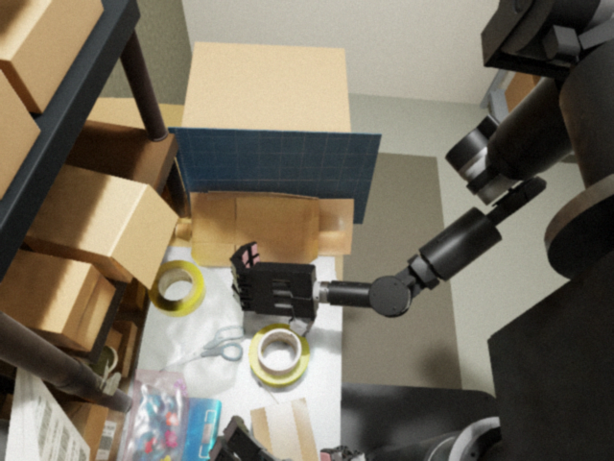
In the actual world, the surface at x=342, y=299 is how far from the yellow tape roll at pixel x=193, y=272? Give it in mm. Answer: 369 mm
Estimate the real-world distance between the whitish tape roll at pixel x=271, y=371 and the surface at x=51, y=411. Give it in mm. Answer: 423 mm
How far does the yellow tape roll at pixel x=193, y=272 lie from the point of view of this shot? Give it in mm. Answer: 1053 mm
How far away from the viewer does the surface at x=51, y=411 sit? Give it in mm. Answer: 668 mm
From this vantage point, how far off is the whitish tape roll at pixel x=271, y=371? Give it in mm. Answer: 964 mm
